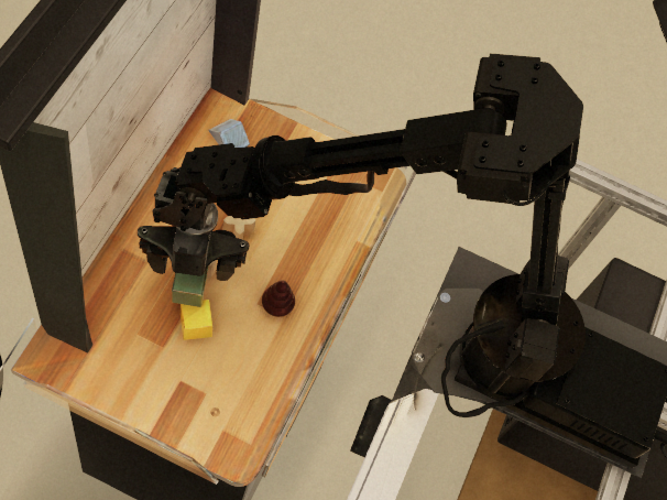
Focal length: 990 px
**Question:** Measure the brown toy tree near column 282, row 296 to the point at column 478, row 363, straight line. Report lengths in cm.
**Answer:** 20.1

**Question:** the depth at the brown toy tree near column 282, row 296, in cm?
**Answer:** 97.6

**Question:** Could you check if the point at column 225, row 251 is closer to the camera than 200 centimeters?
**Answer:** yes

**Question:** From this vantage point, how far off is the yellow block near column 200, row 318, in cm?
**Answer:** 96.1

